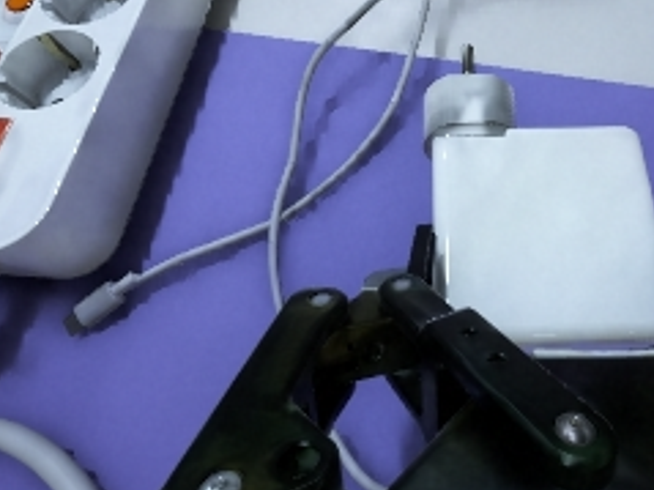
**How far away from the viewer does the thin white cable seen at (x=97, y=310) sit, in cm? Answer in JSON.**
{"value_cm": 21.3}

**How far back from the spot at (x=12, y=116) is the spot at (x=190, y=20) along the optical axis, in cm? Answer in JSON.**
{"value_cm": 3.9}

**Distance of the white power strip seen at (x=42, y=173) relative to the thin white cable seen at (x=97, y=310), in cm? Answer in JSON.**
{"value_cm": 5.4}

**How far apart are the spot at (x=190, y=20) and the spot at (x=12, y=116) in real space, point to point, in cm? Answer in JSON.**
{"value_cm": 8.7}

